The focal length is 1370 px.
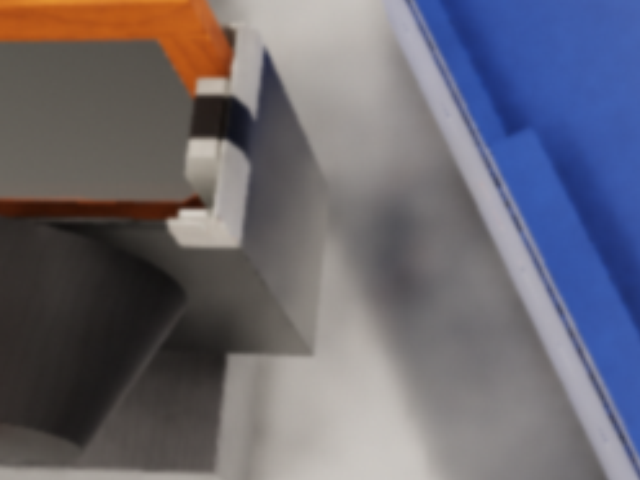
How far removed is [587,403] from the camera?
378 millimetres

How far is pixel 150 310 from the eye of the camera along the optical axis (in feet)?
1.10

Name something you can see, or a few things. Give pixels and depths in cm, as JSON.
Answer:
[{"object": "stand", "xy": [184, 313], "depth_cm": 36.4}]

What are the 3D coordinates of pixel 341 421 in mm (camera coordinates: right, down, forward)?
(7, 57, 431)

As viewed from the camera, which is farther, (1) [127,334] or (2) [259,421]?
(2) [259,421]

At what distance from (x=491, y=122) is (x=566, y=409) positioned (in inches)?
4.04

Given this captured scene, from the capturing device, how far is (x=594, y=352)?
0.34 metres

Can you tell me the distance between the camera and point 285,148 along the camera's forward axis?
0.35 m

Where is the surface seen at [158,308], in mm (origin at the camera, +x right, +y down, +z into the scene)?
(-40, 17, 337)

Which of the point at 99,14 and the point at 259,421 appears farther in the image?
the point at 259,421

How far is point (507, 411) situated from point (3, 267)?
7.02 inches

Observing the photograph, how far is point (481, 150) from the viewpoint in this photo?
373 millimetres

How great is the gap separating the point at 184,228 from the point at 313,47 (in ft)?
0.63

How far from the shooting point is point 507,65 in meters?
0.38

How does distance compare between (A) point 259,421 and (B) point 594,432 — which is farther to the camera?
(A) point 259,421

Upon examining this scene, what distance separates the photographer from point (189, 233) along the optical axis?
0.31 meters

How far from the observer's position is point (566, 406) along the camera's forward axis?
1.379ft

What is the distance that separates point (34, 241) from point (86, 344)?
0.093 feet
